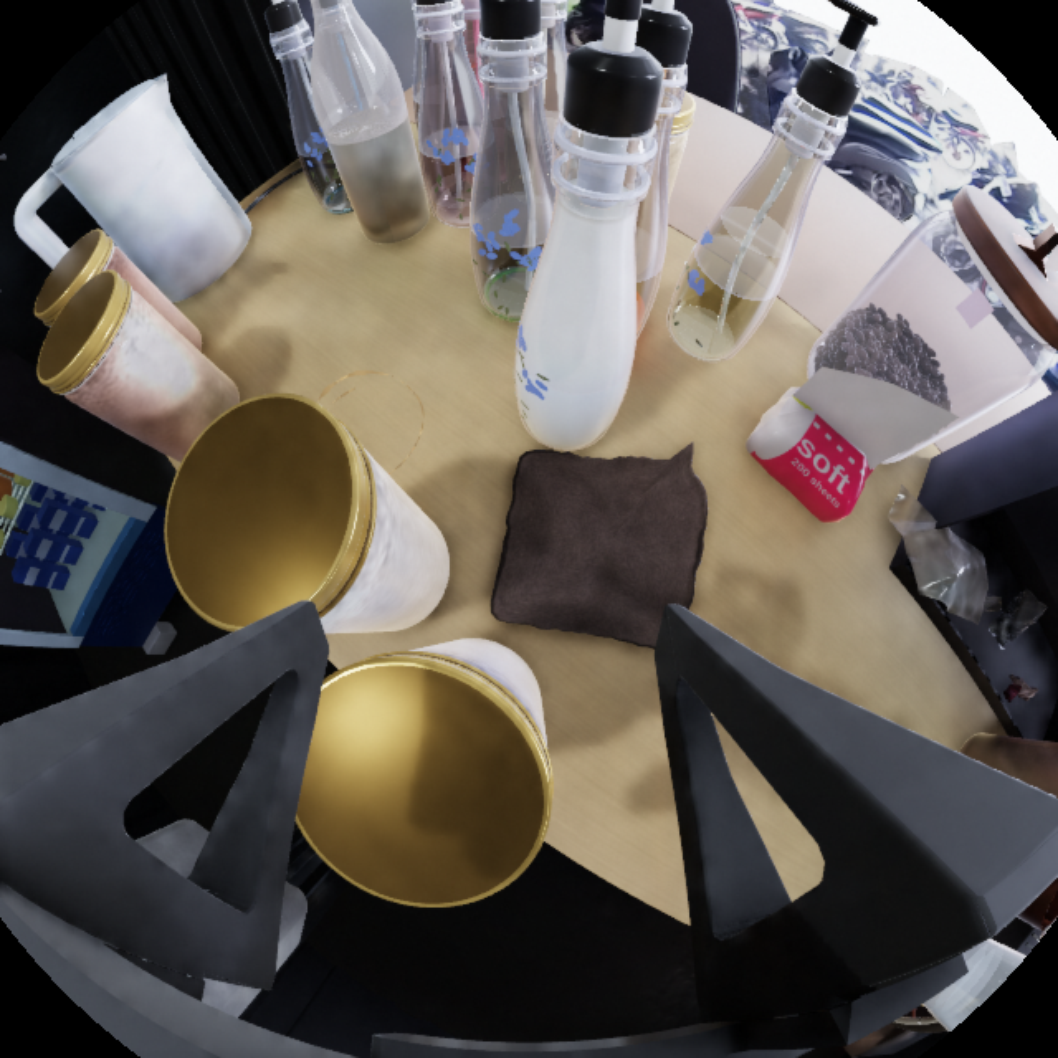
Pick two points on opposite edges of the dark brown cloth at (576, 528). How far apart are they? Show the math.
Actual size ≈ 13.9 cm
Opposite edges: (506, 516), (702, 550)
Size in the image = sqrt((702 - 506)^2 + (550 - 516)^2) = 199 px
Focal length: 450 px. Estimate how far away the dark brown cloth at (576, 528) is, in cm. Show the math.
Depth = focal length * actual size / size in the image = 450 * 13.9 / 199 = 31.4 cm
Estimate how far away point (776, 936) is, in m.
0.032
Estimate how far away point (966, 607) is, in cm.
25.3
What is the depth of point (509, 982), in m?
1.004
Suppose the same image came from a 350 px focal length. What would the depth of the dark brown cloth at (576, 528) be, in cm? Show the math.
Depth = focal length * actual size / size in the image = 350 * 13.9 / 199 = 24.4 cm
